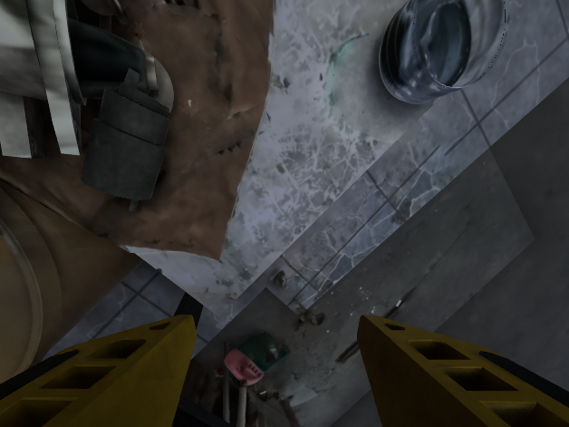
> How far do I shift left or right to line up with the pale metal housing at (45, 36) in m?
left 0.131
> How far am I from the round translucent container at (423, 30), measured at the fingertips in m?
0.288
> camera image wise should i go up or down to be aiming at the pale metal housing at (45, 36)
up
> In gripper-forward terms, how far away is the dark grey solenoid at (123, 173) from the tips in m?
0.104
> Robot, is pixel (155, 84) under 0.4 m from your finger tips?
Yes.
